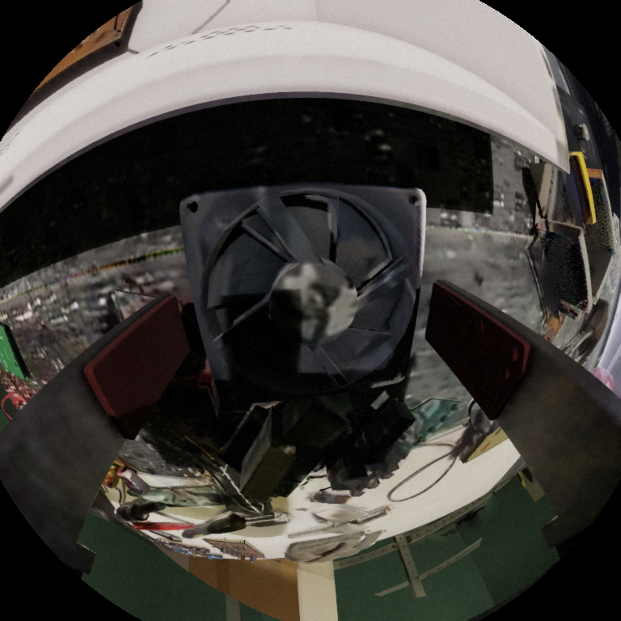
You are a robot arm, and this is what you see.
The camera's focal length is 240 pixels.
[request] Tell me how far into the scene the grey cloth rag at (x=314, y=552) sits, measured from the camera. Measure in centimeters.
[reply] Somewhere near 24.1 centimeters.
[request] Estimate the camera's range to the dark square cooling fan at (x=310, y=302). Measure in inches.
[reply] Its depth is about 3.2 inches.
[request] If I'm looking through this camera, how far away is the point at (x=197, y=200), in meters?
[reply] Looks like 0.063 meters.
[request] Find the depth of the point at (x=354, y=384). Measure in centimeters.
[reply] About 9.9 centimeters.
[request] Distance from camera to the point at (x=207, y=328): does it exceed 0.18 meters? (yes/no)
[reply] No
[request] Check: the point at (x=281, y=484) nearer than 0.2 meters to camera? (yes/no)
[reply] Yes
